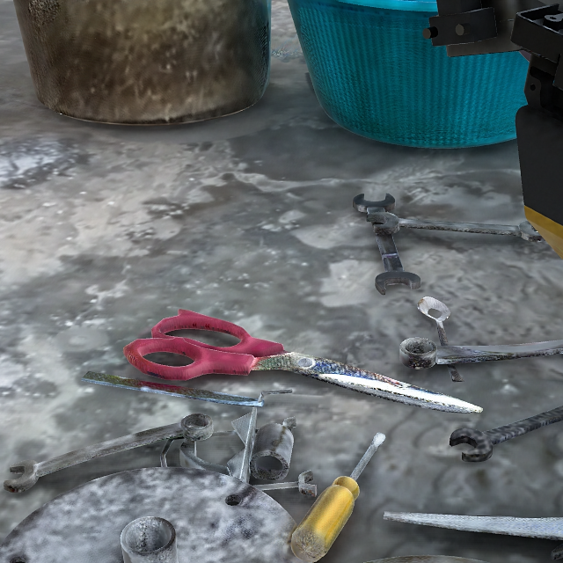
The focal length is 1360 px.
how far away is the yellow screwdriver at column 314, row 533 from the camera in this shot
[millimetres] Roughly 637mm.
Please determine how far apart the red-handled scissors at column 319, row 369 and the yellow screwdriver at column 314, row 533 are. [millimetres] Close to 175mm.
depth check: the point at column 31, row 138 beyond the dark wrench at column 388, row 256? Yep
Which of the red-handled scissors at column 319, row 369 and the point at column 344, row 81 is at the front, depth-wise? That's the red-handled scissors at column 319, row 369.
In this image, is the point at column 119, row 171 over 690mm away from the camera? Yep
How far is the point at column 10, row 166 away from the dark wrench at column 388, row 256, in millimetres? Around 344mm, point to point.
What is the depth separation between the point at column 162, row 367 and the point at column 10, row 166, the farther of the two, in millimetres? The point at column 10, row 166 is farther by 305mm.
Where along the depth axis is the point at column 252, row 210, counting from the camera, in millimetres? Approximately 1018mm.
